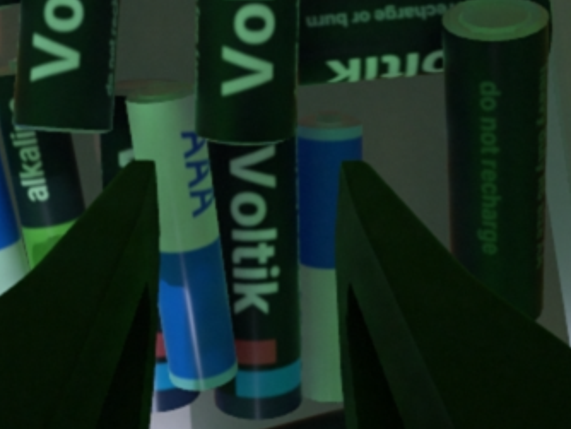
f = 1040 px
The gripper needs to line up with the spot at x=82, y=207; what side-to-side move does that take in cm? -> 2.5 left
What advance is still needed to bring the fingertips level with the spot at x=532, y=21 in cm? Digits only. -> 2.2
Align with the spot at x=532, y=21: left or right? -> right
